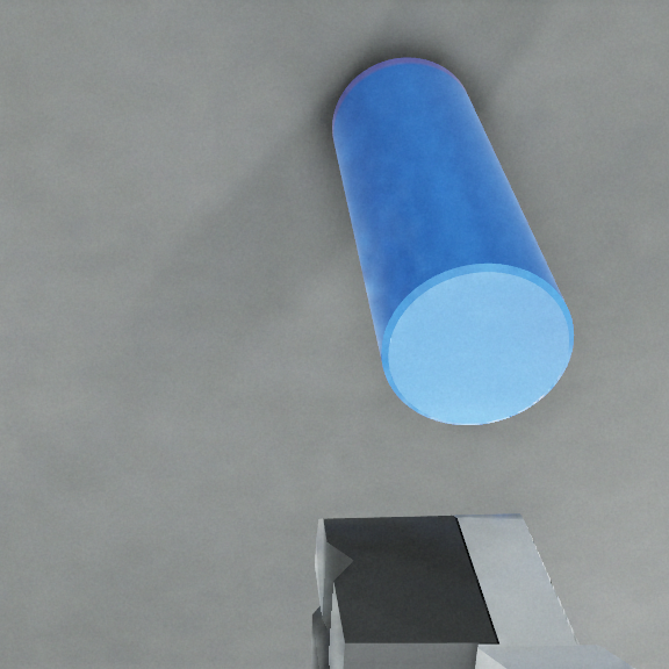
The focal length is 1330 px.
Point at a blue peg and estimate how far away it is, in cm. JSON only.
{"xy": [501, 303], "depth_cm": 10.9}
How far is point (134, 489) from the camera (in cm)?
18.4
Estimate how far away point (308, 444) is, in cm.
18.0
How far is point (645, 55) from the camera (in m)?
0.152
